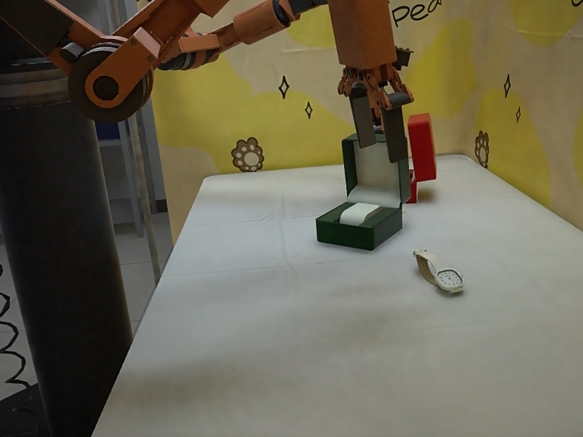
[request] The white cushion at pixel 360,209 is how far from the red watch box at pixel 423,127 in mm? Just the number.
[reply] 212
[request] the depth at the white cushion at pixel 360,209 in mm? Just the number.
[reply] 952
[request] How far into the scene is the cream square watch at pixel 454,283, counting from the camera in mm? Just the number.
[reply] 746
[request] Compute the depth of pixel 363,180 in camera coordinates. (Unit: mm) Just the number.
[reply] 1031
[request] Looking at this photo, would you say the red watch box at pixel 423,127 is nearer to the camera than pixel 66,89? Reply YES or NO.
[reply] NO
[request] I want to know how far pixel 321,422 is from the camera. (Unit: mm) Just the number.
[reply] 539
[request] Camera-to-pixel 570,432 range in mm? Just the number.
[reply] 498
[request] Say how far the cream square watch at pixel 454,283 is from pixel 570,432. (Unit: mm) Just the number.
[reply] 269
